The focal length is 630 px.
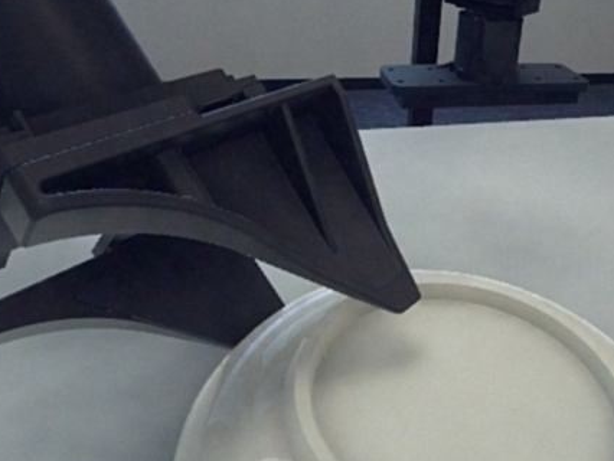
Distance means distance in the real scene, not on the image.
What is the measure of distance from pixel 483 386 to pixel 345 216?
0.074 metres

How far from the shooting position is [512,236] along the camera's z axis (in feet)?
1.193

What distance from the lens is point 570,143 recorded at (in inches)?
19.18

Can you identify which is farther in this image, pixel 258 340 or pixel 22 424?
pixel 22 424

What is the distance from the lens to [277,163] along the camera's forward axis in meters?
0.201

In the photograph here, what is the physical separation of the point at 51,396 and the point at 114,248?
2.50 inches

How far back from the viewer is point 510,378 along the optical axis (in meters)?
0.214

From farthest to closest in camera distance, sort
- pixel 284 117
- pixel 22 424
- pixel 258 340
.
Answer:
1. pixel 22 424
2. pixel 258 340
3. pixel 284 117

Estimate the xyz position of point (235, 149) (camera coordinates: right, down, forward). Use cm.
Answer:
(-2.1, -2.5, 19.5)

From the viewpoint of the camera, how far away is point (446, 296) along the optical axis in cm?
24.6

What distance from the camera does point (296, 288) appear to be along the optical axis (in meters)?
0.325

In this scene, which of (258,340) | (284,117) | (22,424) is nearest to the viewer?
(284,117)

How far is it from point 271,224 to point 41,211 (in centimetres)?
6.6

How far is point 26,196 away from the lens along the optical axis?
0.146m

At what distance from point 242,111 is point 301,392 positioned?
0.282 feet

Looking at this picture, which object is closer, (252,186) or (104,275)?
(252,186)

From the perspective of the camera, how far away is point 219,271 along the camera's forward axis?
274 millimetres

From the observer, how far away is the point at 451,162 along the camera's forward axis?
457mm

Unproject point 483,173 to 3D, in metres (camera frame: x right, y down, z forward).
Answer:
(0.126, -0.041, 0.439)

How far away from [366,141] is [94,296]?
288 mm

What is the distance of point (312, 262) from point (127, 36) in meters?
0.101

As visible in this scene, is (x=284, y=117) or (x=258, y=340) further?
(x=258, y=340)

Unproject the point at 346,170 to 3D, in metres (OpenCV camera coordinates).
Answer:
(0.014, -0.020, 0.212)
